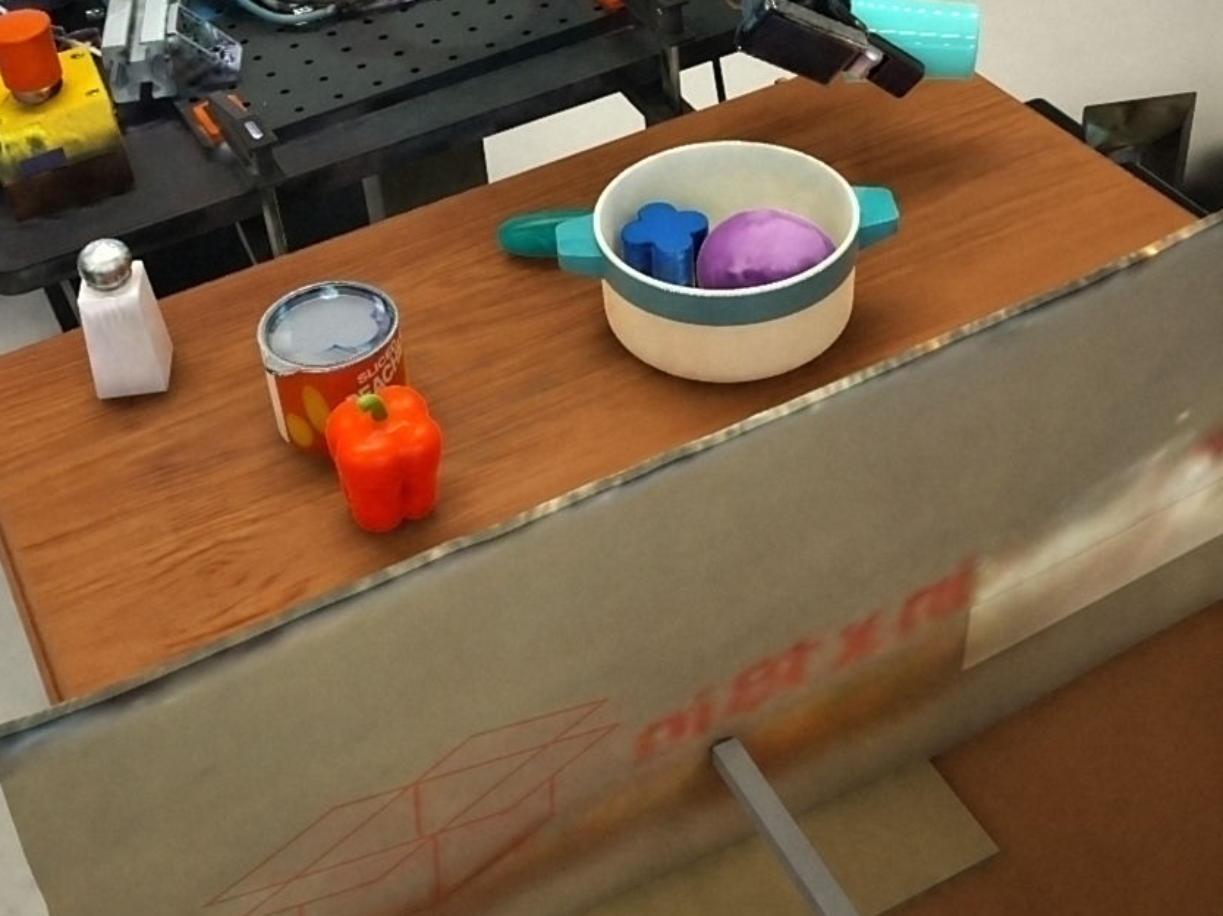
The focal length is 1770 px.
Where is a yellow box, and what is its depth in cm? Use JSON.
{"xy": [56, 135], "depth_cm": 99.7}
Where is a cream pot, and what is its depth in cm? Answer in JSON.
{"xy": [726, 173], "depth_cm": 89.1}
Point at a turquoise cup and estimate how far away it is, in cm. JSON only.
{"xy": [955, 35], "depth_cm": 91.2}
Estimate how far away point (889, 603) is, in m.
0.696
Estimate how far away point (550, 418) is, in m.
0.820
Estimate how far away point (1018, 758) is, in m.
0.780
